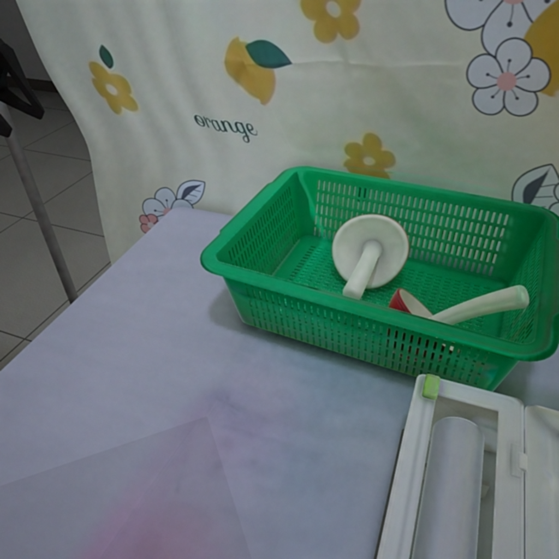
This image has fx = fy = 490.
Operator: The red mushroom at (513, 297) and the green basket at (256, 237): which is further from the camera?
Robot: green basket
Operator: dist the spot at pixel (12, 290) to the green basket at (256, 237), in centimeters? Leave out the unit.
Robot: 157.4
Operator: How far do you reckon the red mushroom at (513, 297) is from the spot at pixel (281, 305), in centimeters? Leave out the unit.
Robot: 22.6
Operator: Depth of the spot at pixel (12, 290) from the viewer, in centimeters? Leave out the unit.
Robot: 183.5
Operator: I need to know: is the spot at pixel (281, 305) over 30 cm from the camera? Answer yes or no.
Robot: yes
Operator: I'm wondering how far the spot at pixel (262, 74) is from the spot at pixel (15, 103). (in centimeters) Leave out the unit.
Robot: 30.0
